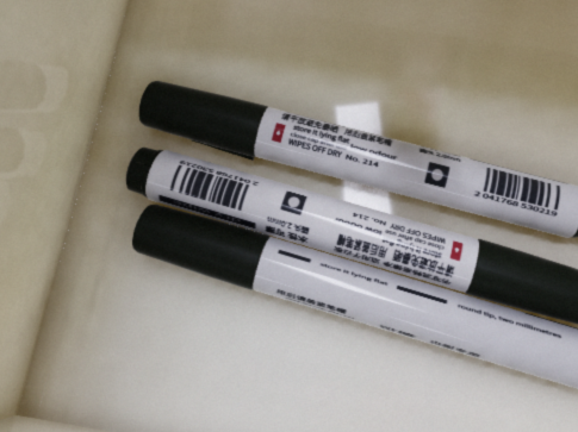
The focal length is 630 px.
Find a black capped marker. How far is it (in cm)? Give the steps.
Position in the image: (408, 238)
Edge pixels: (128, 165), (475, 267)
Size in pixels = sqrt((475 - 128)**2 + (267 - 165)**2) = 362 px
Actual size ~ 10.1 cm
Distance from the camera = focal length * actual size / size in pixels = 630 * 10.1 / 362 = 17.6 cm
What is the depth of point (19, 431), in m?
0.159
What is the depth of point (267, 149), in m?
0.183
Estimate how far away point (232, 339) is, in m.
0.181
